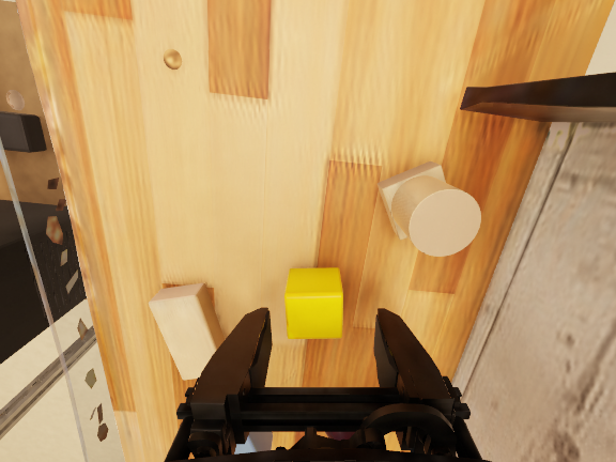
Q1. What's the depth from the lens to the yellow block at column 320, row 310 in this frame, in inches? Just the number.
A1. 5.7

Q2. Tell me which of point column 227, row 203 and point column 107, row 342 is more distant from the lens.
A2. point column 107, row 342

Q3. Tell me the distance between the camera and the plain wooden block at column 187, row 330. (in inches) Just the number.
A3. 6.7

